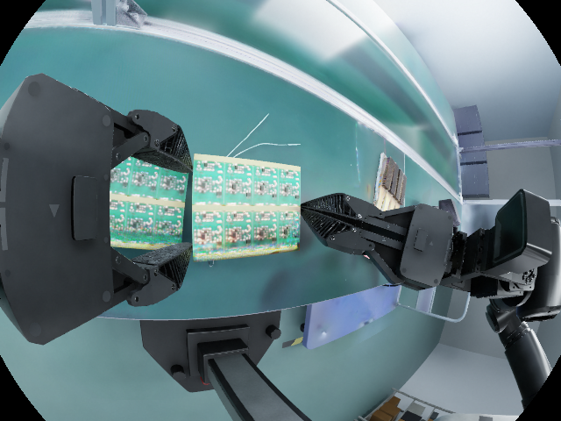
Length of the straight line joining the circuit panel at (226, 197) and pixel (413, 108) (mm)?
825
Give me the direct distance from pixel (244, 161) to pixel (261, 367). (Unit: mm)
1423
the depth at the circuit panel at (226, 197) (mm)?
199
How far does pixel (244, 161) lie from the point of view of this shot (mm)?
209
